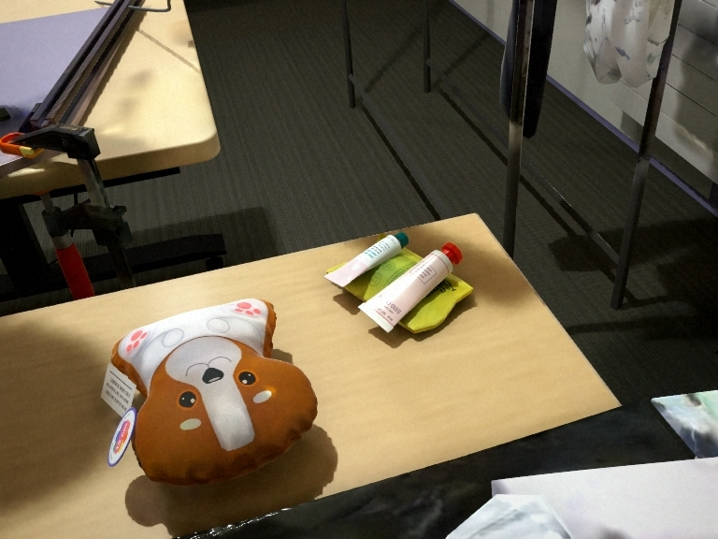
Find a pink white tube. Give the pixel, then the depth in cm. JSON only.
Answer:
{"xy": [353, 267], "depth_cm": 52.3}

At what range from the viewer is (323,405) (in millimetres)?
451

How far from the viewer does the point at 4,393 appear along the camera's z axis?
1.575 ft

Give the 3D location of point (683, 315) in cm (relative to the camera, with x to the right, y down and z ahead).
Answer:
(71.1, 10.1, 159.1)

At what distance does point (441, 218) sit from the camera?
1957 millimetres

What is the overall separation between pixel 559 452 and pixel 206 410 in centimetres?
18.9

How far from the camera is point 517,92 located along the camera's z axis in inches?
47.63

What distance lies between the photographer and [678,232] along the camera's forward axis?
6.006ft

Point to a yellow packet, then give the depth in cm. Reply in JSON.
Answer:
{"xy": [425, 319], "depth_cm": 49.3}

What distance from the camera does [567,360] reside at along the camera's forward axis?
18.36 inches

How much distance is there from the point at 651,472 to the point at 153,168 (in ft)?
1.87

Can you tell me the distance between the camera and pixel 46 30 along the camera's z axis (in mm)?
1021

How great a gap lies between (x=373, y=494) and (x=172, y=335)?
0.14 metres

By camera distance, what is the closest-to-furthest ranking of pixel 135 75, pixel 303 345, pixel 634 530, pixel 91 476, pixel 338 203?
pixel 634 530 < pixel 91 476 < pixel 303 345 < pixel 135 75 < pixel 338 203

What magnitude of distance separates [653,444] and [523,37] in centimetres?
89.7

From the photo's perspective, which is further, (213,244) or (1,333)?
(213,244)

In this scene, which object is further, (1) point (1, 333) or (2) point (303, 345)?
(1) point (1, 333)

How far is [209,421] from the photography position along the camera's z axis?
14.82 inches

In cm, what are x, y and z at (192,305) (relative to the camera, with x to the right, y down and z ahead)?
(-12.4, 2.7, 53.8)

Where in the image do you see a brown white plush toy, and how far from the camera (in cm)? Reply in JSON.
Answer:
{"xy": [192, 385], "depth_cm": 38.9}
